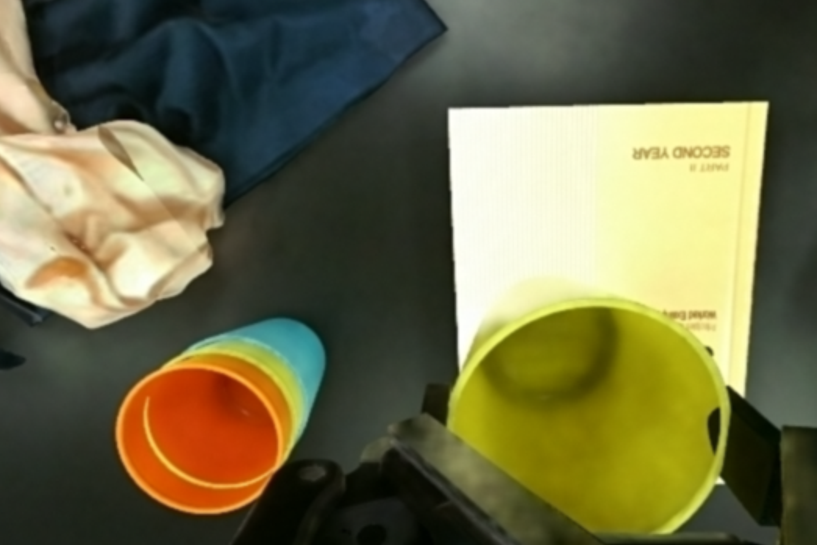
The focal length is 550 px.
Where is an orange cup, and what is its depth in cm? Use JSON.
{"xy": [197, 398], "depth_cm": 32.2}
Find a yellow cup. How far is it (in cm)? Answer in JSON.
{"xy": [281, 374], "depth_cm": 28.6}
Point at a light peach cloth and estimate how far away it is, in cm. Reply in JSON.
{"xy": [119, 219], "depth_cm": 30.4}
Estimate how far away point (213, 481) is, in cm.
29.2
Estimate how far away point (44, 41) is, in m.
0.32
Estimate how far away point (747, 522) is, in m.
0.42
